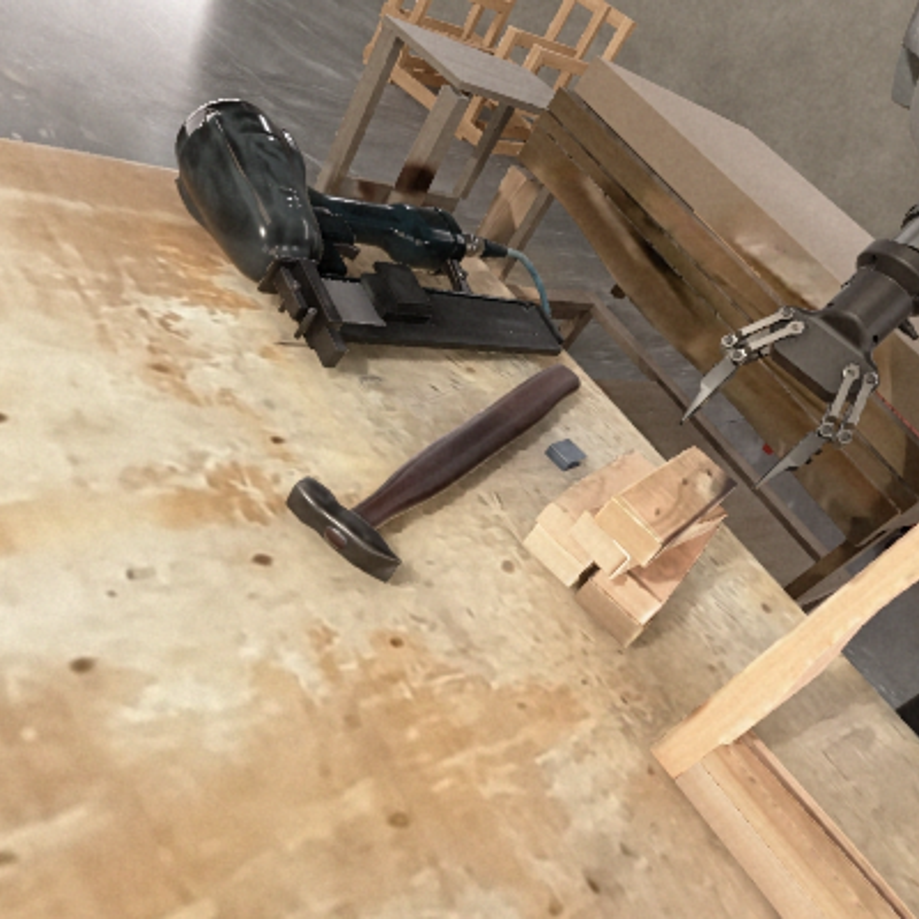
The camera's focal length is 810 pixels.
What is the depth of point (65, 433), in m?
0.48
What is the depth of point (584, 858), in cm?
43.1
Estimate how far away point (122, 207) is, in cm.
69.1
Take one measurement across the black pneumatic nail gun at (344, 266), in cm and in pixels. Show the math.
Physical size ≈ 33.3 cm
Edges: (179, 176), (503, 353)
Size in pixels = √((503 − 179)² + (353 − 176)²) = 369 px
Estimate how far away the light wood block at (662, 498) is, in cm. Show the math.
Physical size ≈ 4.9 cm
Edges: (643, 476), (689, 529)
Size in pixels = √((689 − 643)² + (529 − 476)²) = 70 px
Depth = focal length × physical size / size in pixels = 810 × 4.9 / 70 = 56.7 cm
